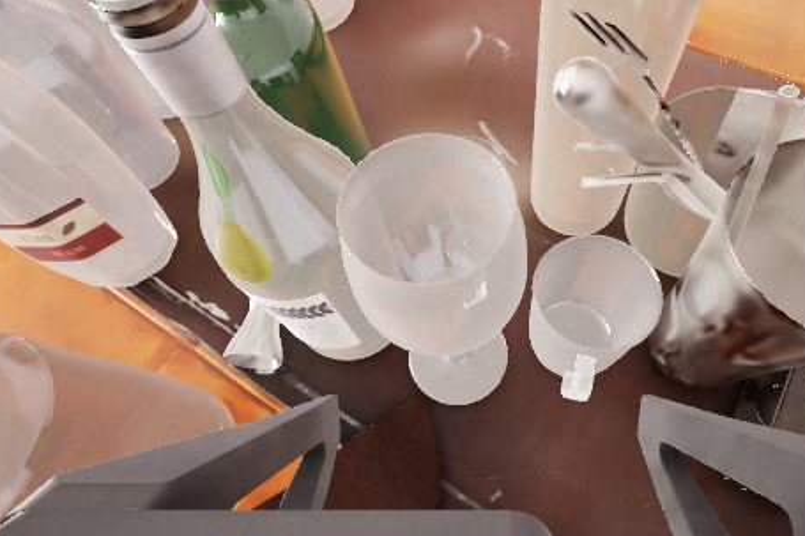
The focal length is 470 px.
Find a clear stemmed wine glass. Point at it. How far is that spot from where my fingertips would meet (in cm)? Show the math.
Where the fingertips would meet: at (489, 415), depth ≈ 14.0 cm
Clear stemmed wine glass: at (402, 209), depth ≈ 22.9 cm
Forward = object depth - fingertip depth = 22.9 - 14.0 = 8.9 cm
Right of the fingertips ≈ -3.7 cm
Down from the fingertips ≈ -7.2 cm
Straight-line distance = sqrt(forward^2 + right^2 + down^2) = sqrt(8.9^2 + (-3.7)^2 + (-7.2)^2) = 12.0 cm
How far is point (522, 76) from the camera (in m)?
0.455
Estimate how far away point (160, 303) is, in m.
0.371
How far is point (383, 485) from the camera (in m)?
0.299
